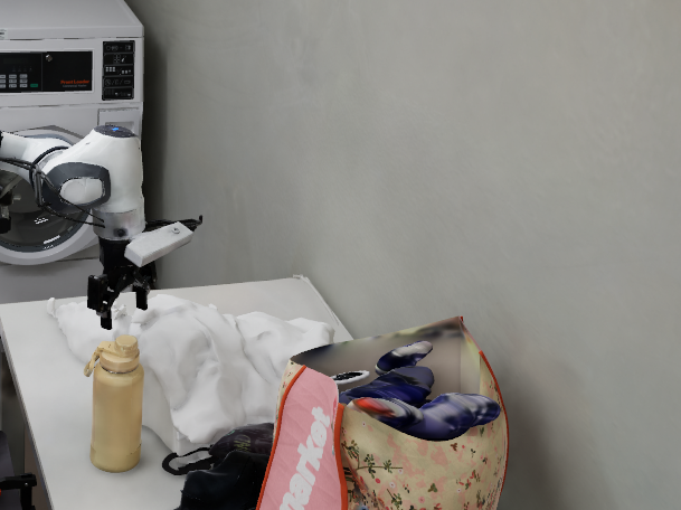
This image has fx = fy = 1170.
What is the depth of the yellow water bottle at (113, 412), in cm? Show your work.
True size ≈ 9.0 cm
Endpoints: (91, 412), (142, 412)
Size in pixels = 142 − 91 = 51 px
Distance from the camera = focal length × true size ÷ size in pixels = 1170 × 9.0 ÷ 51 = 206.5 cm
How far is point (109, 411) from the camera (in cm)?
207.6
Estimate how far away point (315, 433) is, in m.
1.78
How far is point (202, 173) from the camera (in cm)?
365.3
